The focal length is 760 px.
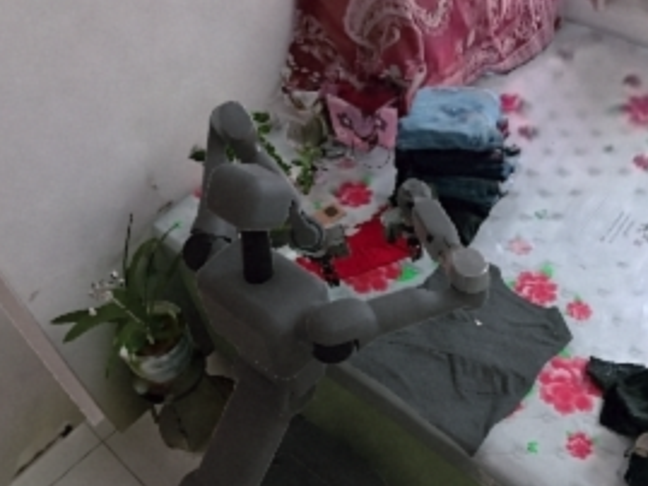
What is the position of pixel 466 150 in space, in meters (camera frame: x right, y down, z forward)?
(0.425, -0.276, 2.244)

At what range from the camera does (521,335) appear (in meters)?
2.04

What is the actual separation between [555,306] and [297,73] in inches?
49.61

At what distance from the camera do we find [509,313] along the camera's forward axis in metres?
2.11

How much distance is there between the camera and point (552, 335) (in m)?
2.02

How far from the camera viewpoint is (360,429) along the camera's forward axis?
8.118 feet

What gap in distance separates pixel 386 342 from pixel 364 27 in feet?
3.57

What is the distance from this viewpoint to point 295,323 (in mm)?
1668

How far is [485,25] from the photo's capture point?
8.740 ft

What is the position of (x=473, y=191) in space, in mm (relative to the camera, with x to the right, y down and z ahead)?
(454, -158, 2287)

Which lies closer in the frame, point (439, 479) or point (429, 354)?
point (429, 354)

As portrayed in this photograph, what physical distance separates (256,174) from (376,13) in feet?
3.78

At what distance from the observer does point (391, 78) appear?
2.53 metres

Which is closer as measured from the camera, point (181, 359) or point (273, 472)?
point (273, 472)

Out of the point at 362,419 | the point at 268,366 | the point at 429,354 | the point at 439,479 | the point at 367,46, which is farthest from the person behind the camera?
the point at 367,46

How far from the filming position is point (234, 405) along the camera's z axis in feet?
6.49

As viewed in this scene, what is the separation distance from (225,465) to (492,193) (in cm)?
112.8
